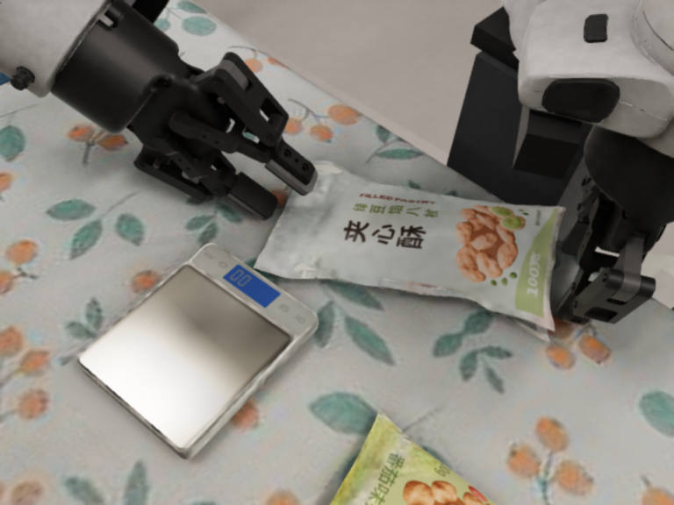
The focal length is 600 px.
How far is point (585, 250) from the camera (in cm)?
36.6
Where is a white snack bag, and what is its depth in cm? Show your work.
Pixel: (505, 266)
Edges: (284, 208), (551, 273)
Apparent size = sqrt((551 - 284)**2 + (273 - 208)**2) = 275 px
Real size ~ 20.1 cm
Distance from the camera = focal length * real size / apparent size = 600 * 20.1 / 275 = 43.9 cm
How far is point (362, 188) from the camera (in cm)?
47.3
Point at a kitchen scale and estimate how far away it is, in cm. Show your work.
Pixel: (206, 351)
Edges: (129, 412), (262, 275)
Apparent size = sqrt((262 - 129)**2 + (412 - 275)**2) = 191 px
Real size ~ 12.6 cm
Distance from the camera = focal length * real size / apparent size = 600 * 12.6 / 191 = 39.6 cm
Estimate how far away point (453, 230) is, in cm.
42.3
